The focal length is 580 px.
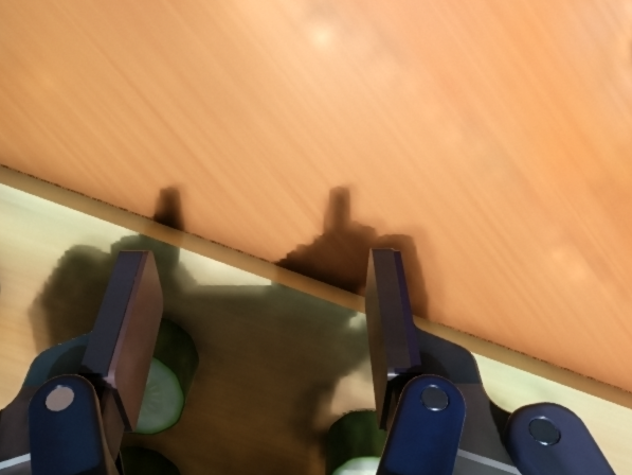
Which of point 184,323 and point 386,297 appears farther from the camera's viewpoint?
point 184,323

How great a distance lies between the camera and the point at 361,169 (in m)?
0.209

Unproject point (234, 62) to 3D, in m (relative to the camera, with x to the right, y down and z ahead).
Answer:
(-0.028, -0.060, 0.196)

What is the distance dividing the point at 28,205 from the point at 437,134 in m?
0.145

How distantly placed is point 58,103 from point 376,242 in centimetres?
12.5

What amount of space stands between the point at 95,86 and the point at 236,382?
4.70 inches

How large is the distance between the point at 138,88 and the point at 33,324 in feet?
0.313

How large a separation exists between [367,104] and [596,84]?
0.255ft

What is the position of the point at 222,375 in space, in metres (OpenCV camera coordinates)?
(-0.035, 0.052, 0.221)

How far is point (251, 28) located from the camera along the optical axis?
19.3 centimetres

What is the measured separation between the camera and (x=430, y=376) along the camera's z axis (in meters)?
0.111

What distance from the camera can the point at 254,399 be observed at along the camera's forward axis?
224 millimetres

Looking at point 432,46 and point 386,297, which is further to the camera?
point 432,46

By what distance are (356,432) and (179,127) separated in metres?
0.127

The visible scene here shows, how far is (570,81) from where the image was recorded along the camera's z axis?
0.652 ft

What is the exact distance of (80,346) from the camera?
122 mm

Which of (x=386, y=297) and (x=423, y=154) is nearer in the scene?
(x=386, y=297)

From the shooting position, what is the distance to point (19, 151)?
20.7 centimetres

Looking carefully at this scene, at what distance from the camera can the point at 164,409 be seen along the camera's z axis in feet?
0.644

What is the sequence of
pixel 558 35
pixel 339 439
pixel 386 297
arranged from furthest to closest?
pixel 339 439 → pixel 558 35 → pixel 386 297

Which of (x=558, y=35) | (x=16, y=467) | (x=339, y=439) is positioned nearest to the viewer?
(x=16, y=467)

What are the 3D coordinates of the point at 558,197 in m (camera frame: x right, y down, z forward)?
(0.088, -0.014, 0.213)

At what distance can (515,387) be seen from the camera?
0.728ft
